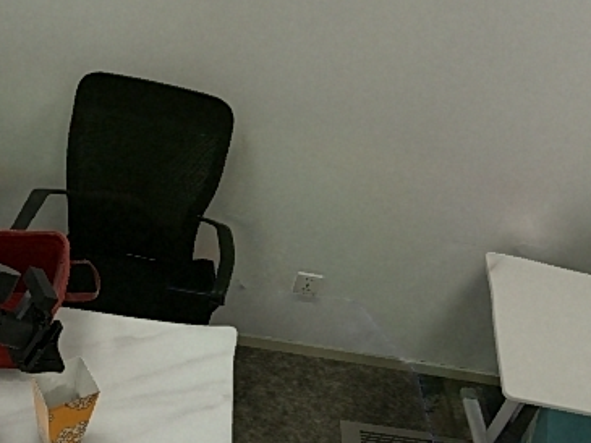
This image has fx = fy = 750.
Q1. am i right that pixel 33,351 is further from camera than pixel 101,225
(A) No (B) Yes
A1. (A)

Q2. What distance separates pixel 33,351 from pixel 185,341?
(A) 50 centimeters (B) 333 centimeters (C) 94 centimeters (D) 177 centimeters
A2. (A)

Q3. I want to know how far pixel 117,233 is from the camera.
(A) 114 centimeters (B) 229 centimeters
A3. (B)

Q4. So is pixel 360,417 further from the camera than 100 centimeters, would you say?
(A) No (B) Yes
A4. (B)

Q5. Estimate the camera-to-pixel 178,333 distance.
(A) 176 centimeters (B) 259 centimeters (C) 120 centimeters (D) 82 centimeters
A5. (A)

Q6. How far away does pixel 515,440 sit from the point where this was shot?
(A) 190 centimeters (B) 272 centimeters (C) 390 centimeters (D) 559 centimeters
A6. (B)

